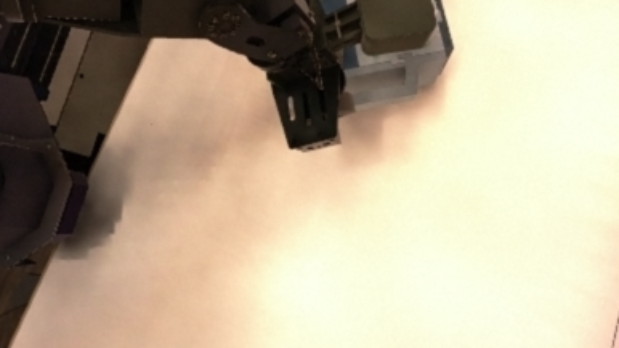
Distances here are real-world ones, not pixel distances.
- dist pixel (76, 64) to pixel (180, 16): 62 cm
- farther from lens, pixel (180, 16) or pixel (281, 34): pixel (281, 34)
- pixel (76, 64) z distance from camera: 67 cm
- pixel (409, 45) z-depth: 26 cm
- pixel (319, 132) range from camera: 30 cm
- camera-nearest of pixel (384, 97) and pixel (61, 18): pixel (61, 18)
